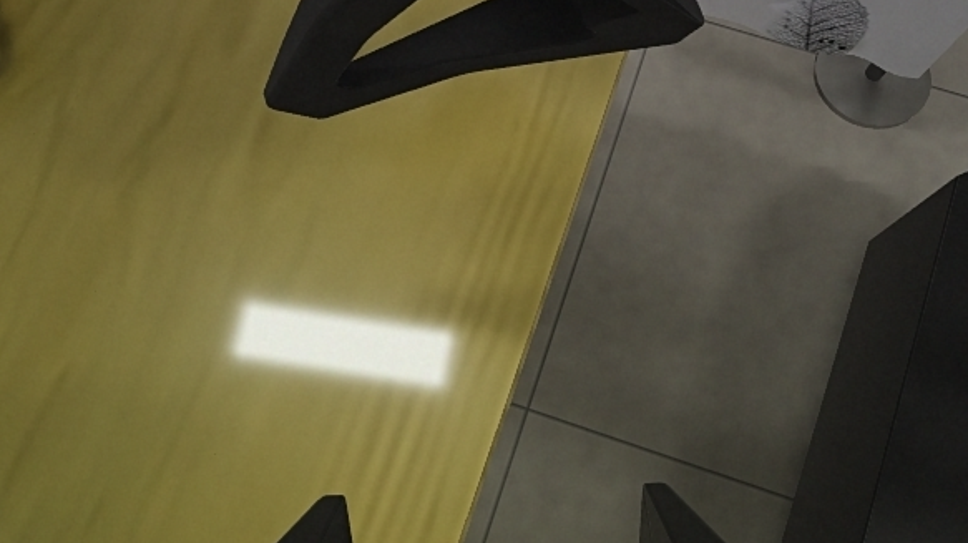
**Left or right of the gripper: the surface at (x=341, y=314)?
A: right
B: left**
B

**Identify whether the surface at (x=35, y=470) is left or right of the gripper in the image.
A: right
B: left**
B

**Determine the axial distance between the fingertips and the surface at (x=341, y=314).
A: 21.9 cm
B: 4.8 cm
C: 7.9 cm
D: 13.2 cm**
D

**how far do I still have to push forward to be even with the surface at (x=35, y=470)
A: 26.5 cm
B: 10.2 cm
C: 16.4 cm**
B

